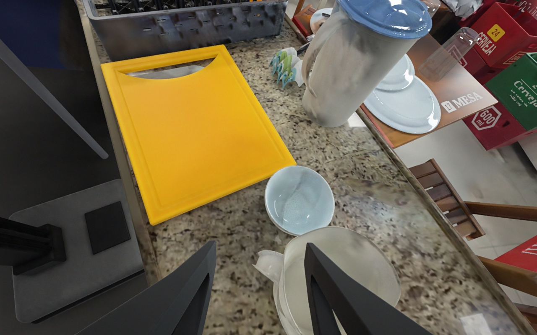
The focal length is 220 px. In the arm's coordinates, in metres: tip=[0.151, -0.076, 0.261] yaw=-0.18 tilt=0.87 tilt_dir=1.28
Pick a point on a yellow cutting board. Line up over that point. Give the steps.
Yellow cutting board: pixel (176, 124)
Spot straight below the gripper: (235, 270)
Error right in the picture ~ -0.147 m
Error up in the picture ~ 0.275 m
Picture right, in the arm's axes = (cos(yaw), sin(yaw)) = (cos(-0.18), sin(-0.18)) = (0.984, -0.179)
Picture up, in the arm's axes = (-sin(yaw), cos(yaw)) = (0.179, 0.984)
Move = error right * picture right + error up * picture up = -0.147 * (0.984, -0.179) + 0.275 * (0.179, 0.984) = (-0.095, 0.297) m
Target = tip + move = (0.151, -0.076) + (-0.095, 0.297) = (0.056, 0.221) m
Length of the move = sqrt((-0.095)**2 + 0.297**2) = 0.312 m
Lined up already (within 0.02 m)? 0.312 >= 0.02, so no
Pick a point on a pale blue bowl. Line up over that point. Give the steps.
Pale blue bowl: pixel (287, 192)
Spot straight below the gripper: (235, 270)
Error right in the picture ~ 0.091 m
Error up in the picture ~ 0.144 m
Picture right, in the arm's axes = (cos(yaw), sin(yaw)) = (cos(-0.18), sin(-0.18)) = (0.984, -0.179)
Picture up, in the arm's axes = (-sin(yaw), cos(yaw)) = (0.179, 0.984)
Move = error right * picture right + error up * picture up = 0.091 * (0.984, -0.179) + 0.144 * (0.179, 0.984) = (0.115, 0.125) m
Target = tip + move = (0.151, -0.076) + (0.115, 0.125) = (0.266, 0.049) m
Length of the move = sqrt(0.115**2 + 0.125**2) = 0.170 m
Lined up already (within 0.02 m)? 0.170 >= 0.02, so no
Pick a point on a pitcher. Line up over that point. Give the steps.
Pitcher: pixel (334, 91)
Spot straight below the gripper: (235, 270)
Error right in the picture ~ 0.167 m
Error up in the picture ~ 0.332 m
Picture right, in the arm's axes = (cos(yaw), sin(yaw)) = (cos(-0.18), sin(-0.18)) = (0.984, -0.179)
Picture up, in the arm's axes = (-sin(yaw), cos(yaw)) = (0.179, 0.984)
Move = error right * picture right + error up * picture up = 0.167 * (0.984, -0.179) + 0.332 * (0.179, 0.984) = (0.224, 0.297) m
Target = tip + move = (0.151, -0.076) + (0.224, 0.297) = (0.375, 0.221) m
Length of the move = sqrt(0.224**2 + 0.297**2) = 0.372 m
Lined up already (within 0.02 m)? 0.372 >= 0.02, so no
